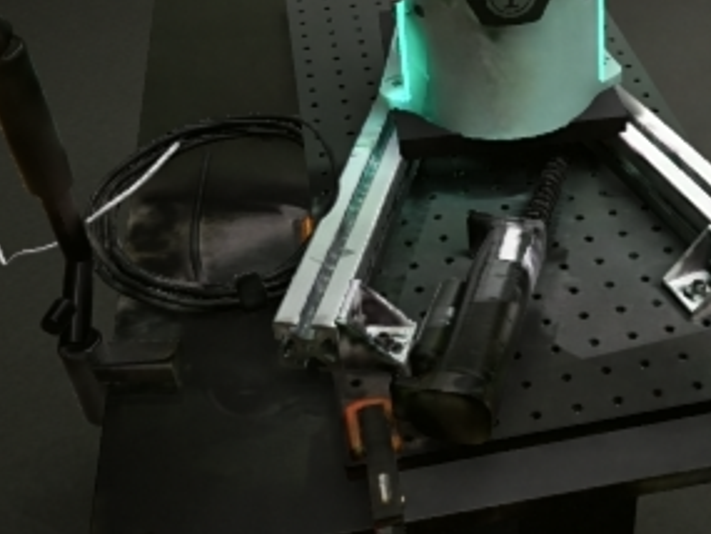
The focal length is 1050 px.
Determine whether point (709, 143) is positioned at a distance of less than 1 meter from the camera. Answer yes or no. Yes
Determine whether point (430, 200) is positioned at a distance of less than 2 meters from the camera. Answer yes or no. Yes
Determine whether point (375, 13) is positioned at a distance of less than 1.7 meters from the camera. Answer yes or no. Yes
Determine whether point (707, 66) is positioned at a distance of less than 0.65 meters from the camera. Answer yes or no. No
